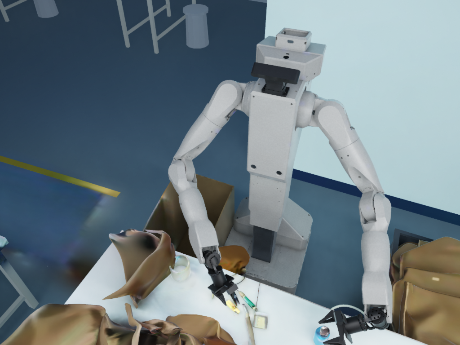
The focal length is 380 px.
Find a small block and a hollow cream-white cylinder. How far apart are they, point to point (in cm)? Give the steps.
Small block: pixel (262, 324), depth ≈ 157.3 cm
Hollow cream-white cylinder: pixel (183, 276), depth ≈ 169.9 cm
Gap in the image plane ≈ 38.0 cm
Depth gap = 169.9 - 157.3 = 12.6 cm
Straight-line distance = sqrt(gap in the image plane^2 + depth gap^2) = sqrt(38.0^2 + 12.6^2) = 40.0 cm
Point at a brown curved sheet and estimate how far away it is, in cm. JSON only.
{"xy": [139, 255], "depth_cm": 174.0}
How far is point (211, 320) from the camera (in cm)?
149.3
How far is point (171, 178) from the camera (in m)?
1.716
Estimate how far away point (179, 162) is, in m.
1.728
